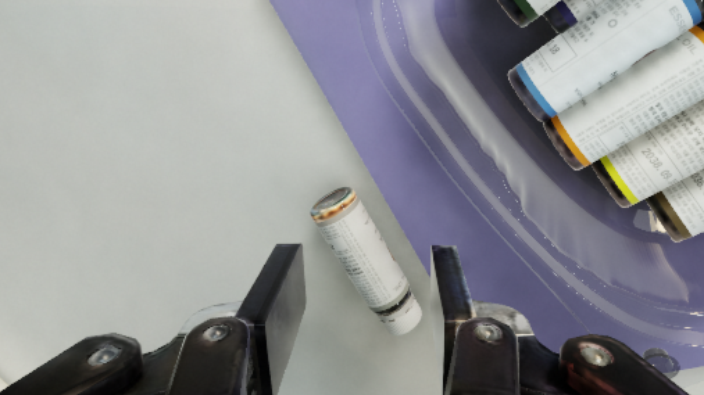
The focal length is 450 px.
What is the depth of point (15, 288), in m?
0.31
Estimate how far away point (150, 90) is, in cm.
22.5
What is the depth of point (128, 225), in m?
0.27
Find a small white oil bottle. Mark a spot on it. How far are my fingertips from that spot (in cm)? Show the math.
Where the fingertips would meet: pixel (367, 272), depth: about 13.4 cm
Small white oil bottle: pixel (370, 268), depth: about 21.3 cm
Forward = object depth - fingertip depth = 21.3 - 13.4 = 7.9 cm
Right of the fingertips: about -0.4 cm
Down from the fingertips: about 1.9 cm
Straight-line distance = sqrt(forward^2 + right^2 + down^2) = sqrt(7.9^2 + (-0.4)^2 + 1.9^2) = 8.1 cm
